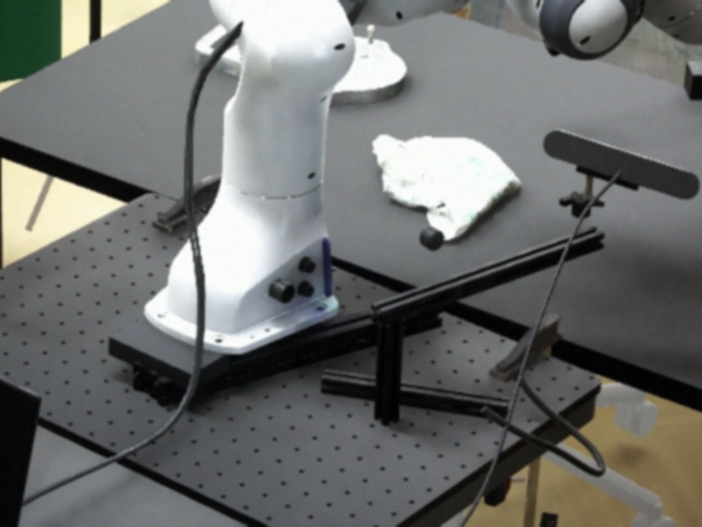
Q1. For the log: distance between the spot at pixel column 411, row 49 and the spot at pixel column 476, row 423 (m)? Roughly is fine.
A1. That's roughly 1.0 m.

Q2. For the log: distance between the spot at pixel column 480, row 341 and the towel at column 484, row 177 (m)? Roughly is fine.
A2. That's roughly 0.4 m.

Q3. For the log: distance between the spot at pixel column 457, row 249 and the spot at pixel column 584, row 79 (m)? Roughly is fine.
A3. That's roughly 0.5 m.

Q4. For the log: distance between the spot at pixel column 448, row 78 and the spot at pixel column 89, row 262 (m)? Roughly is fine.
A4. That's roughly 0.7 m.

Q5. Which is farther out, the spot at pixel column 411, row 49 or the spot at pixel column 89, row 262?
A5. The farther one is the spot at pixel column 411, row 49.

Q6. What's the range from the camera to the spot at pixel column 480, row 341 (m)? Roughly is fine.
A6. Approximately 3.4 m.

